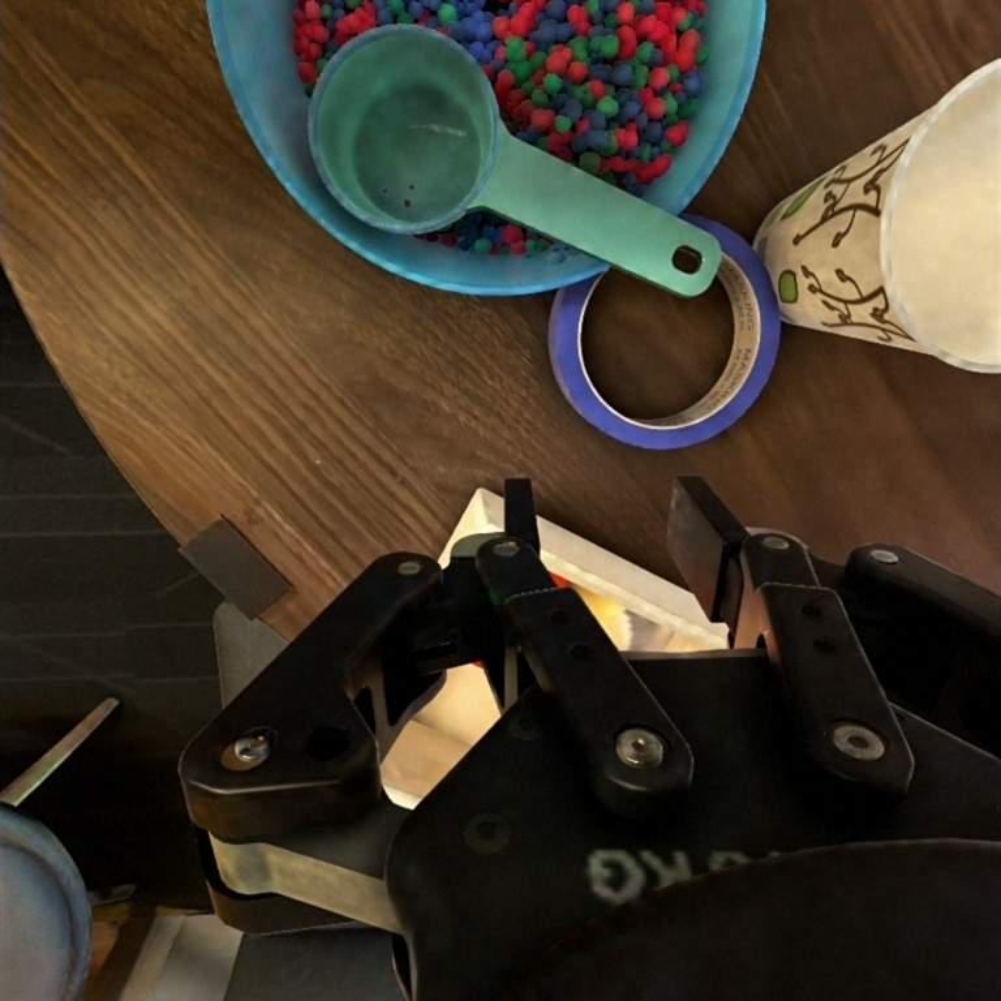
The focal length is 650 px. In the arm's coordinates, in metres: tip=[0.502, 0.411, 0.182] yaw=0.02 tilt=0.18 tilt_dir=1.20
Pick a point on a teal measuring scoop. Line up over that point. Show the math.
Teal measuring scoop: pixel (428, 91)
Where the gripper would land: (529, 429)
Error right in the image: about -0.042 m
Error up in the image: about 0.128 m
Image right, in the arm's axes = (cos(yaw), sin(yaw)) = (cos(0.02), sin(0.02)) = (1.000, 0.020)
Image up, in the arm's axes = (-sin(yaw), cos(yaw)) = (-0.020, 1.000)
Move = error right * image right + error up * image up = -0.042 * (1.000, 0.020) + 0.128 * (-0.020, 1.000) = (-0.045, 0.127) m
New position = tip + move = (0.502, 0.411) + (-0.045, 0.127) = (0.457, 0.538) m
Distance to move = sqrt((-0.045)^2 + 0.127^2) = 0.135 m
Lined up before moving (within 0.02 m)? 0.135 >= 0.02, so no
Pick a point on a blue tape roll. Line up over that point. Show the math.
Blue tape roll: pixel (703, 422)
Where the gripper would land: (529, 429)
Error right in the image: about 0.074 m
Error up in the image: about 0.006 m
Image right, in the arm's axes = (cos(yaw), sin(yaw)) = (cos(0.02), sin(0.02)) = (1.000, 0.020)
Image up, in the arm's axes = (-sin(yaw), cos(yaw)) = (-0.020, 1.000)
Move = error right * image right + error up * image up = 0.074 * (1.000, 0.020) + 0.006 * (-0.020, 1.000) = (0.074, 0.007) m
New position = tip + move = (0.502, 0.411) + (0.074, 0.007) = (0.576, 0.418) m
Distance to move = sqrt(0.074^2 + 0.007^2) = 0.074 m
Lined up before moving (within 0.02 m)? 0.074 >= 0.02, so no
